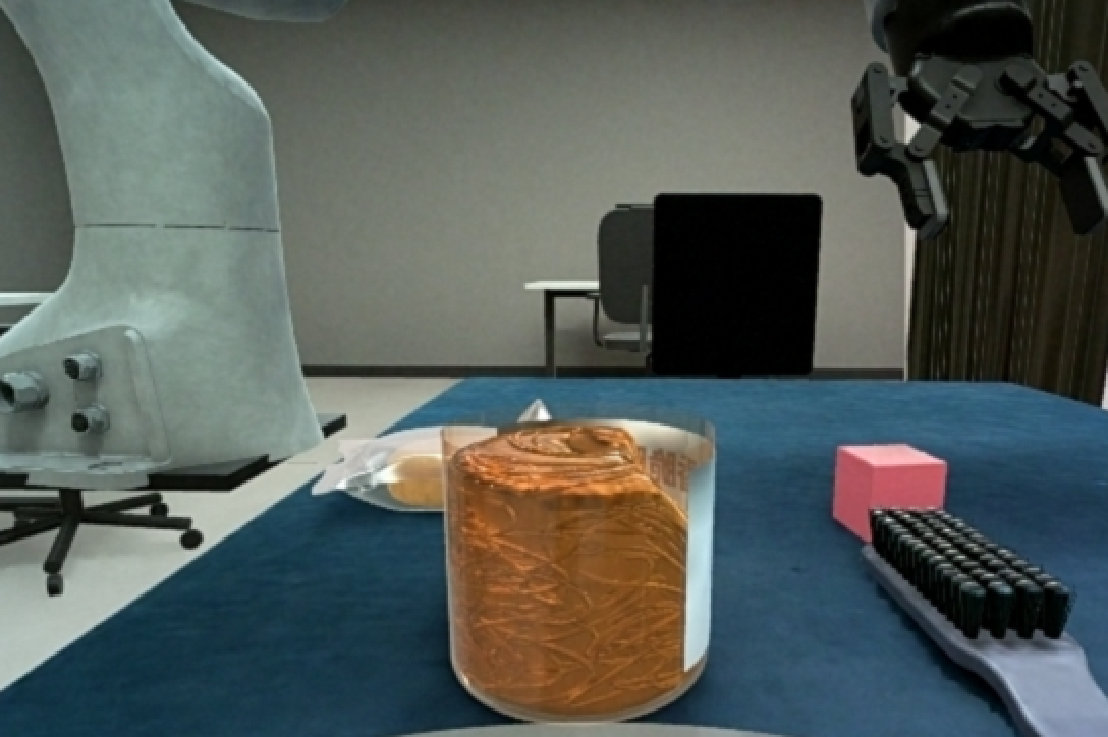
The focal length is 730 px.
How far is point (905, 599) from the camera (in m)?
0.255
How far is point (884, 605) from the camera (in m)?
0.268
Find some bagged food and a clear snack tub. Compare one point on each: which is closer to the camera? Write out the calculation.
Bagged food: at (404, 469), depth ≈ 36.1 cm
Clear snack tub: at (561, 542), depth ≈ 18.1 cm
Depths: 18.1 < 36.1
Closer: clear snack tub
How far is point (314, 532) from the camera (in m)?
0.339
